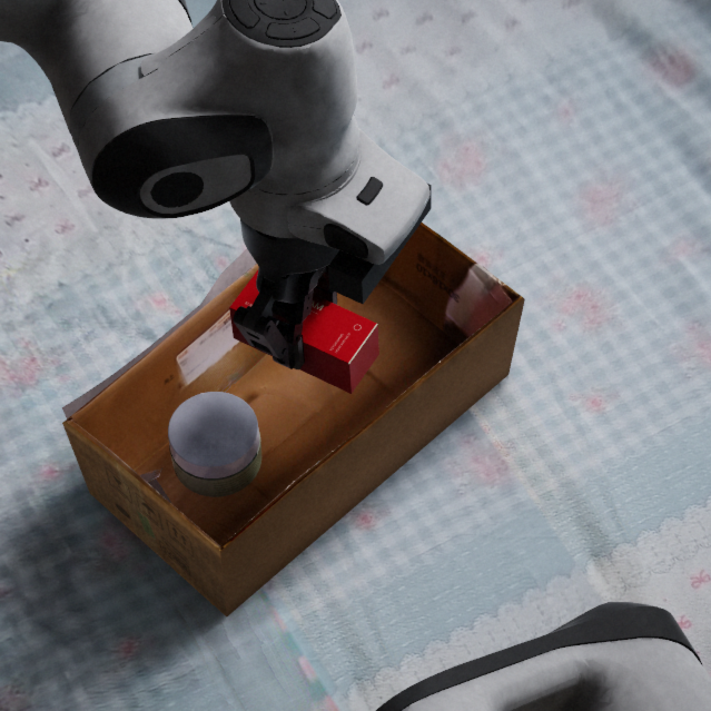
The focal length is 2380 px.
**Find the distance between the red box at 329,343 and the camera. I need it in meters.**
1.66 metres

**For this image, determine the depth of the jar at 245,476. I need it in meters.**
1.76 metres

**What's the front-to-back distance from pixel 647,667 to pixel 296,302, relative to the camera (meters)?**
0.38 metres

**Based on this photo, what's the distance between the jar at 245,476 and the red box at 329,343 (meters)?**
0.15 metres

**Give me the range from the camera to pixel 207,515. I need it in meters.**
1.76 metres

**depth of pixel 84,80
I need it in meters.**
1.44 metres

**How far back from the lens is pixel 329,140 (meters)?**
1.47 metres

